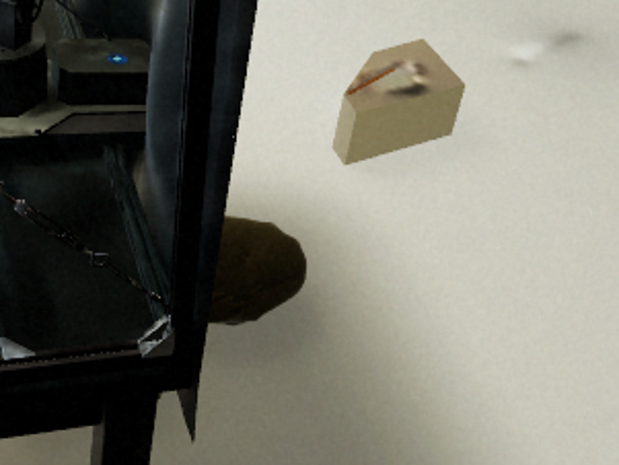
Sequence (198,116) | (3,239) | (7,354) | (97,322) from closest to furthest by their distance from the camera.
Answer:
(198,116)
(7,354)
(97,322)
(3,239)

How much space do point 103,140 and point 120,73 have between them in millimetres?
83

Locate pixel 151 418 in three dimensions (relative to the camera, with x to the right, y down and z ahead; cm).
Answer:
(-15.4, 18.0, 106.8)

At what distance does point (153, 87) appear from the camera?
1.080 meters

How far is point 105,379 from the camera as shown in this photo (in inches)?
39.15

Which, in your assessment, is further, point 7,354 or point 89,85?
point 89,85

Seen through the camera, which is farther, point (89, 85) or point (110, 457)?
point (89, 85)

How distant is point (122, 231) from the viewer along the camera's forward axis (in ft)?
3.822

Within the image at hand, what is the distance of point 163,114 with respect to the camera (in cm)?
103.3

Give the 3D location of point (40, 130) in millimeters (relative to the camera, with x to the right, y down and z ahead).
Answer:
(-301, -114, 1208)

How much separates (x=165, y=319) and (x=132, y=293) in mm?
104

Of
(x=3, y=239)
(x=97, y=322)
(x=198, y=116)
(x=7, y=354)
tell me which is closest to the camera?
(x=198, y=116)

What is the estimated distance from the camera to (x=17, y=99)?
1214mm

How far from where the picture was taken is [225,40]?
865 millimetres

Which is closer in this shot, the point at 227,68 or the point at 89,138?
the point at 227,68

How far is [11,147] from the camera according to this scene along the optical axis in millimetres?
1215

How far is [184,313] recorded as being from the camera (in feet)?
3.261

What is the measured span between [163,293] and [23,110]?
31.2 centimetres

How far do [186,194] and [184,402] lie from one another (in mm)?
289

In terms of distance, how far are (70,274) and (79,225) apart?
0.081 m

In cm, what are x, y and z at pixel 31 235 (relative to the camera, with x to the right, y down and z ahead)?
(-29.0, 0.3, 113.5)

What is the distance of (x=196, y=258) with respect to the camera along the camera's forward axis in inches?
37.41

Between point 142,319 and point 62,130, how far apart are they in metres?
0.287
